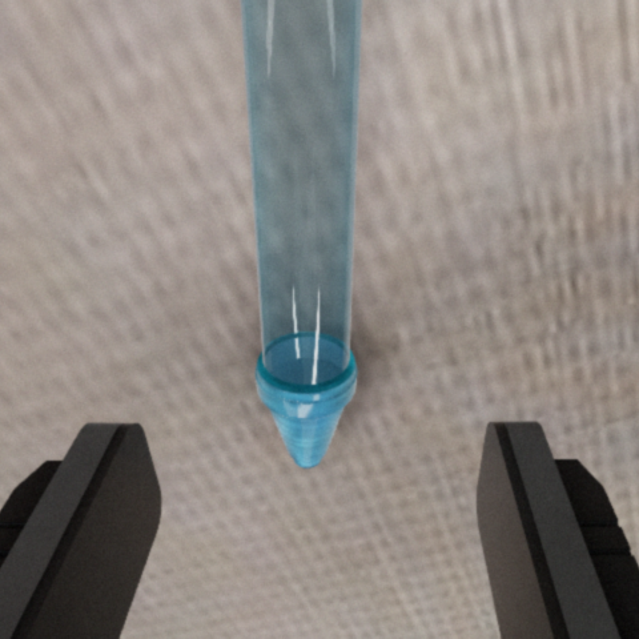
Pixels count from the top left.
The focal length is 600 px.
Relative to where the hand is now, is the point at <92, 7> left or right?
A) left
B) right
A
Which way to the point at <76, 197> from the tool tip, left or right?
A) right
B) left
B
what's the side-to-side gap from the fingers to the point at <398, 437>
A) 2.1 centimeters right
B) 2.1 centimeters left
A
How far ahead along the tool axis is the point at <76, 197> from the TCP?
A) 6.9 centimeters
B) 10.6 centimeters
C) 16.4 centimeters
B
